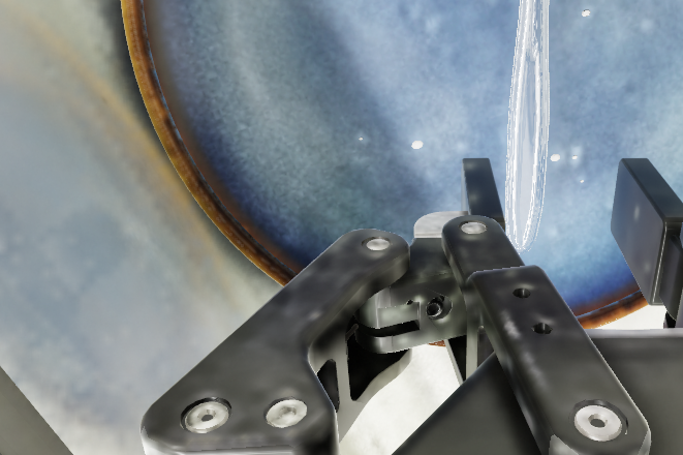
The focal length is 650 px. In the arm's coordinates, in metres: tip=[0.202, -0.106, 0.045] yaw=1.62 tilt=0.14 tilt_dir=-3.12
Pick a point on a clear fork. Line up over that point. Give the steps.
Clear fork: pixel (525, 101)
Where the gripper would land: (526, 156)
Error right in the picture ≈ -0.001 m
Error up in the picture ≈ 0.018 m
Picture right, in the arm's axes = (cos(yaw), sin(yaw)) = (cos(1.62), sin(1.62)) = (-0.049, 0.999)
Picture up, in the arm's axes = (-sin(yaw), cos(yaw)) = (-0.999, -0.049)
Move = error right × picture right + error up × picture up = -0.001 × (-0.049, 0.999) + 0.018 × (-0.999, -0.049) = (-0.018, -0.002) m
Goal = tip + move = (0.202, -0.106) + (-0.018, -0.002) = (0.184, -0.108) m
Distance to move = √((-0.018)² + (-0.002)²) = 0.018 m
Lined up to begin with (within 0.02 m)? 0.018 < 0.02, so yes
